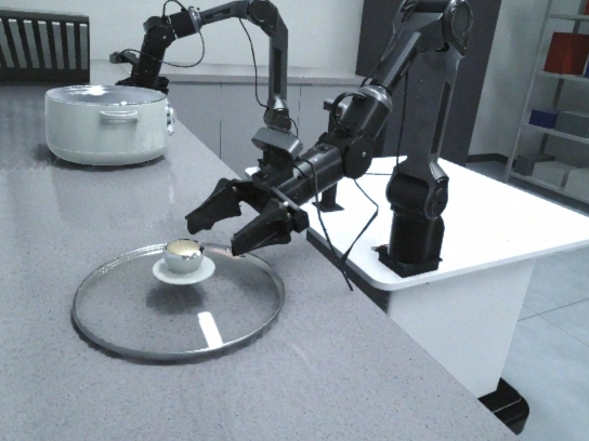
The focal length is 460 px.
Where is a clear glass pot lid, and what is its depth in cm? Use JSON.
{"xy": [243, 295], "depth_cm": 50.5}
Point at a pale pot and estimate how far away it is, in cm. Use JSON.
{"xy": [100, 123], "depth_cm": 88.1}
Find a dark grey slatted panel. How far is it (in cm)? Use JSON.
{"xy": [17, 36], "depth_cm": 156.1}
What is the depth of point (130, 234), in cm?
67.6
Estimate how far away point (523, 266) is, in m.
1.223
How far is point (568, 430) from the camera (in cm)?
150.8
